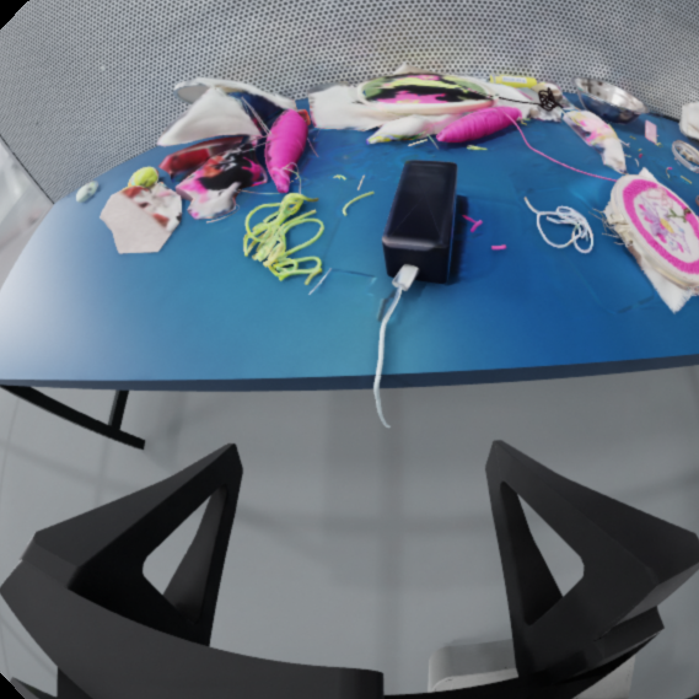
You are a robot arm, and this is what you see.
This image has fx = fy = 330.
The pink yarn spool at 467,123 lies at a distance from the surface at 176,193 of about 17.6 in.
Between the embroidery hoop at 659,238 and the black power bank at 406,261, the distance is 11.6 in.
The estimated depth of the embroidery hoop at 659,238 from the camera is 9.4 in.
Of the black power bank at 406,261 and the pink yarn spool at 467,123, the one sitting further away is the pink yarn spool.
